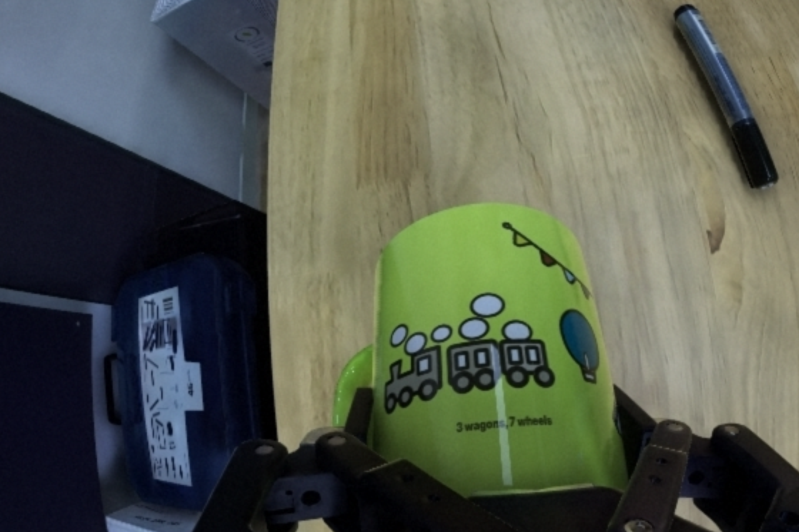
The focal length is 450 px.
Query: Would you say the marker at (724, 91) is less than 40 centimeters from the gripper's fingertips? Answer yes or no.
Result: yes
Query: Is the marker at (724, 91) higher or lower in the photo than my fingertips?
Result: higher
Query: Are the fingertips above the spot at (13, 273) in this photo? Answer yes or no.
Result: no
